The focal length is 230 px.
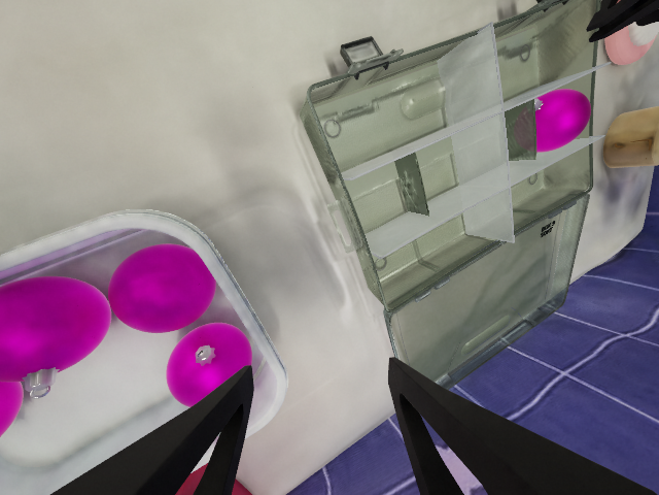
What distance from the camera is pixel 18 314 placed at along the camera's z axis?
0.116m

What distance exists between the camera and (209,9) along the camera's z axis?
15.5 cm

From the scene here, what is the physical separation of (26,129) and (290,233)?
0.174m

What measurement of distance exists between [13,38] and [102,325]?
17.1cm

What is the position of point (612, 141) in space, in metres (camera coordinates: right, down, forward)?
(0.400, -0.149, 0.325)

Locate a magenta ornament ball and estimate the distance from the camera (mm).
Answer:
(170,274), 134 mm

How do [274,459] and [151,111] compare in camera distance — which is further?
[274,459]

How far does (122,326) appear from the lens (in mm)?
177

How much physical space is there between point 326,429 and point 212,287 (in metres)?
0.237

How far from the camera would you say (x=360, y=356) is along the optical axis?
0.267 metres

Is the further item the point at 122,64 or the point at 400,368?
the point at 122,64

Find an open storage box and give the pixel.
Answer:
[482, 155]

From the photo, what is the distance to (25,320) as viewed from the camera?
0.116 metres

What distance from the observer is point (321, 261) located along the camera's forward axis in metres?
0.224

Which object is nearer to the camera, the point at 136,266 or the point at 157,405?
the point at 136,266

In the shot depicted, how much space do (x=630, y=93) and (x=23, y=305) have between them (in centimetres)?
67.4

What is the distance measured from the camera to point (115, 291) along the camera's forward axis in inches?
5.03

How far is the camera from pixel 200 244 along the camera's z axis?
0.121 m

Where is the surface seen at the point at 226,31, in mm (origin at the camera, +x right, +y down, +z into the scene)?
(-72, -151, 160)
